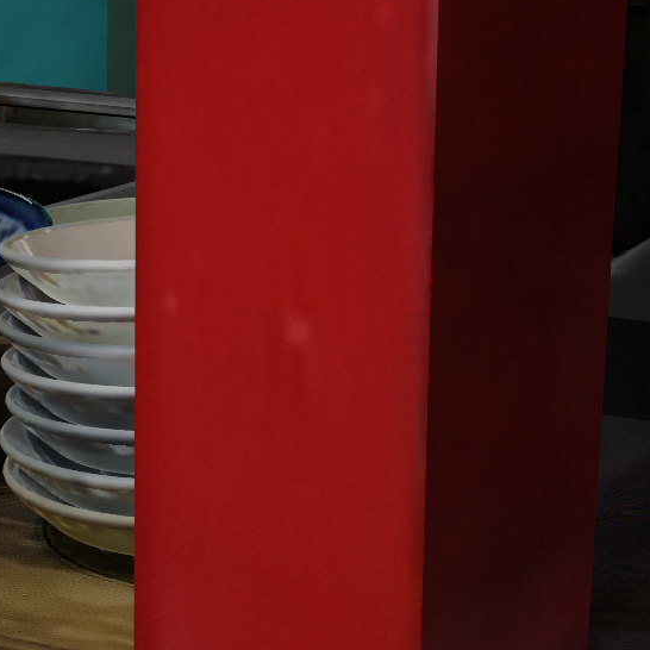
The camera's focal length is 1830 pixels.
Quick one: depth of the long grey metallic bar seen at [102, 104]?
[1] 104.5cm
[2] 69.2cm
[1]
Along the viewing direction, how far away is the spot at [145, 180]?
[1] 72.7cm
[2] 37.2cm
[2]
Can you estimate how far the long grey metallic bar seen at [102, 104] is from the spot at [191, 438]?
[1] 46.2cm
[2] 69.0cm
[2]
